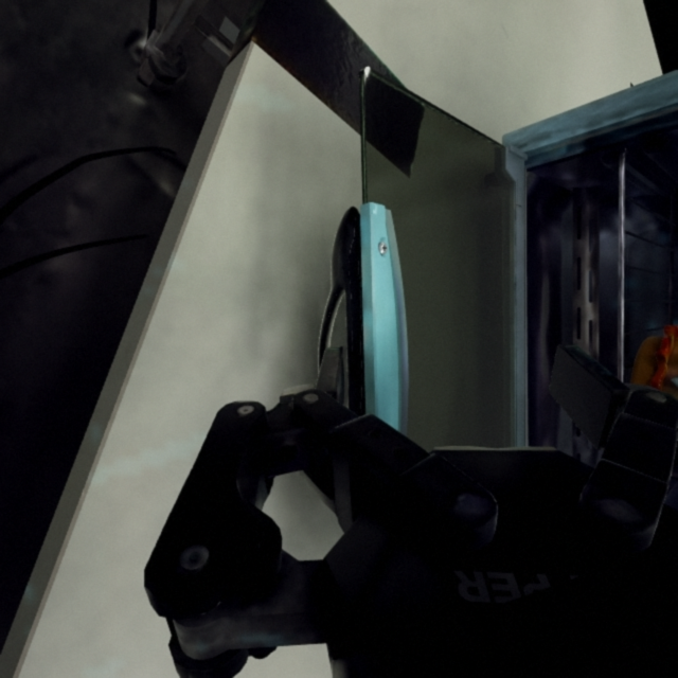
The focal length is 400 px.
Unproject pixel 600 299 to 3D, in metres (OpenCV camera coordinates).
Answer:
(0.232, -0.035, 0.356)

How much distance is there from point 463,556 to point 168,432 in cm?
12.1

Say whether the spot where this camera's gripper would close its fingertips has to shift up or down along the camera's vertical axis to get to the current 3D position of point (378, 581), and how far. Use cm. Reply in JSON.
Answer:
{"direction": "down", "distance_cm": 3.4}

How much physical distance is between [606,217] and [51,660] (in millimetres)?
446

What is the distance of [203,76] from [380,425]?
1.101m

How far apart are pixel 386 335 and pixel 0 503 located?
2.874 ft

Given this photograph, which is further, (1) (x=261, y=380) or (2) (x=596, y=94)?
(2) (x=596, y=94)

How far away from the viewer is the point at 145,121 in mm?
855

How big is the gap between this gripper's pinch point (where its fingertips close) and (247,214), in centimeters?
10.3

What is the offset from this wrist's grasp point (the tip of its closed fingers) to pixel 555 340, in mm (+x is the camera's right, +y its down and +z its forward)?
(129, -6, 148)

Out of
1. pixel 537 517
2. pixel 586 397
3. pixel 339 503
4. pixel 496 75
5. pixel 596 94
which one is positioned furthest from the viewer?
pixel 596 94

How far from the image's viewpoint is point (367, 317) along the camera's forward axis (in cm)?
16.2

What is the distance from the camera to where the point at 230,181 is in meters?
0.169

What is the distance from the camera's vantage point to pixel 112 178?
81.6cm

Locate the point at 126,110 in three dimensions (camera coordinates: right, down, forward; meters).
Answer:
(-0.440, -0.473, 0.830)

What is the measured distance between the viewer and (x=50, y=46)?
0.744 meters

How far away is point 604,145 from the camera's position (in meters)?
0.232

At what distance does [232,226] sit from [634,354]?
1.135 ft

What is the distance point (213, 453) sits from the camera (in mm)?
96

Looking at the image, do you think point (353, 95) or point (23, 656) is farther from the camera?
point (353, 95)

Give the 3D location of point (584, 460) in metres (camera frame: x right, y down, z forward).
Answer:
(0.192, 0.095, 0.313)

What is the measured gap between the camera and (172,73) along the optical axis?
0.799 m

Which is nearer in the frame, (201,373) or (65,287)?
(201,373)

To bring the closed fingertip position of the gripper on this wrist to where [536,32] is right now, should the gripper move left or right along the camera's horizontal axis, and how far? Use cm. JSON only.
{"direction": "right", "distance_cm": 13.4}

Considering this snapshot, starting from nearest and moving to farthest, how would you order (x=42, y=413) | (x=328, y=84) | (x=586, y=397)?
(x=586, y=397) < (x=328, y=84) < (x=42, y=413)

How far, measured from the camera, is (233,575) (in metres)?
0.069

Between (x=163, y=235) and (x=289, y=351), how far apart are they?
7.5 cm
